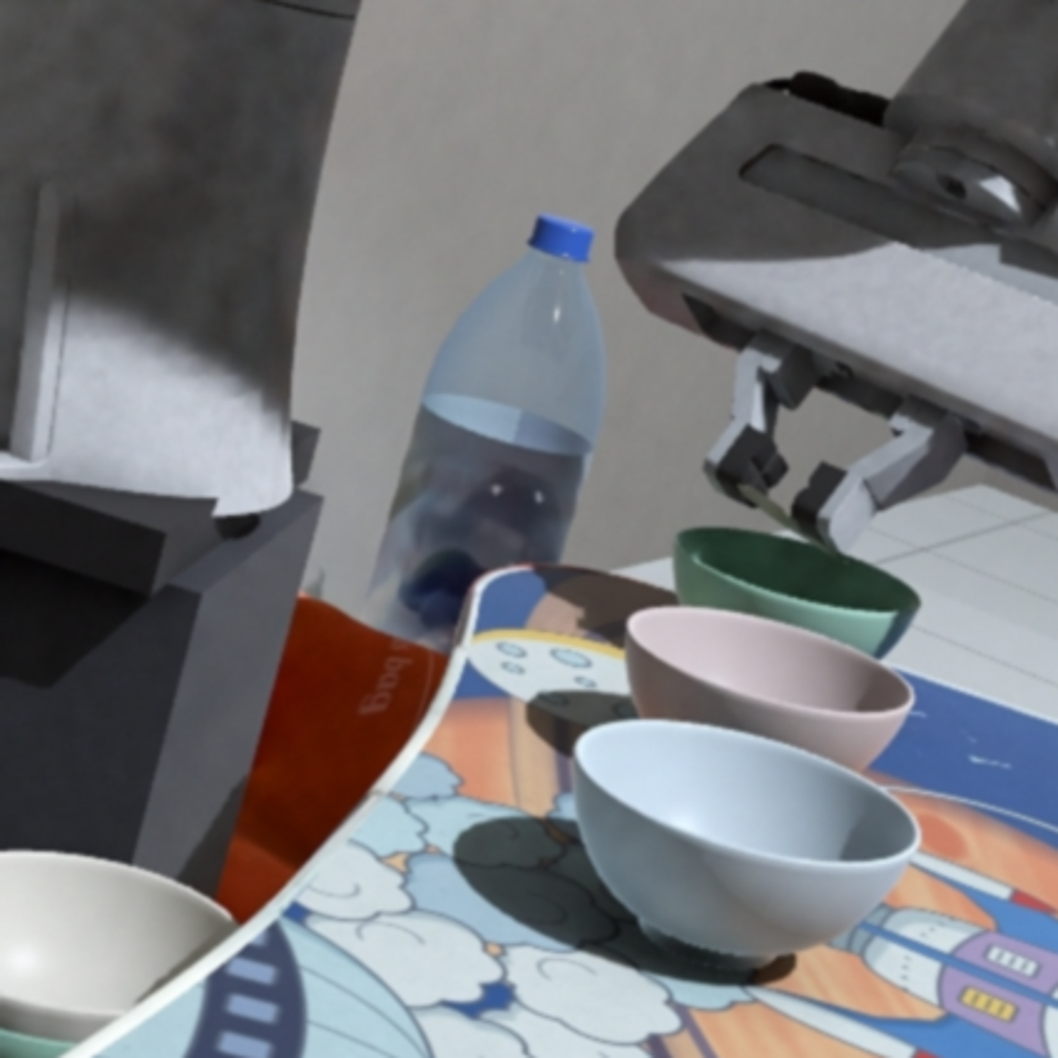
For a two-finger grasp, how wide is the bowl at column 730, row 812 in inches? Answer: 2.6 inches
From the camera, how far is the bowl at column 730, row 812 in inches? Answer: 21.7 inches
